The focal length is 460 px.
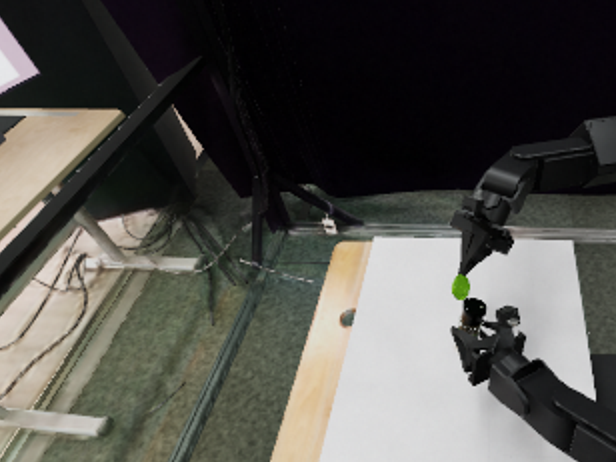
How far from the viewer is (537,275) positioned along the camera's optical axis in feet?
3.14

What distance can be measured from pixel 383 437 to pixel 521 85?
4.367ft

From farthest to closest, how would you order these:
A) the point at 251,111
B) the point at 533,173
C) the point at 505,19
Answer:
1. the point at 251,111
2. the point at 505,19
3. the point at 533,173

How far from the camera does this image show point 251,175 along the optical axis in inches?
79.99

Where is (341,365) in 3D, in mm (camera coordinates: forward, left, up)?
(954, -76, -282)

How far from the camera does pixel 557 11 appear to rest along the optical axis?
4.579 ft

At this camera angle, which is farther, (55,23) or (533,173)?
(55,23)

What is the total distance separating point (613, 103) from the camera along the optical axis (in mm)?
1469

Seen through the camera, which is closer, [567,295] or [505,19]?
[567,295]

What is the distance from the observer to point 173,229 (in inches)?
96.03

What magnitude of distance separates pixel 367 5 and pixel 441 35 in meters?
0.25

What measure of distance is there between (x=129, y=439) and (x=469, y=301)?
4.549 ft

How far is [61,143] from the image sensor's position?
1.67m

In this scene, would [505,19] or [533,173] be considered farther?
[505,19]

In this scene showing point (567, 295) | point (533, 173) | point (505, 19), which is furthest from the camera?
point (505, 19)

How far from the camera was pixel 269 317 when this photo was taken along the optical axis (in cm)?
188.2

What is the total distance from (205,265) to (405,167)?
965 millimetres

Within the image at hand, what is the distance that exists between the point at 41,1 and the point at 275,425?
1.65m

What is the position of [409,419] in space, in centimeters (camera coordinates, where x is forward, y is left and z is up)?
(80.1, -18.8, -34.9)

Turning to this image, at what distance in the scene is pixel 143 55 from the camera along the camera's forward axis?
159.8 cm

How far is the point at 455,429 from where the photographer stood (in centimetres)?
75.8

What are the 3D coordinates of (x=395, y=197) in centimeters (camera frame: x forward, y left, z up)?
(223.7, -44.2, 15.9)

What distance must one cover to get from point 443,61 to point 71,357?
1.73 metres
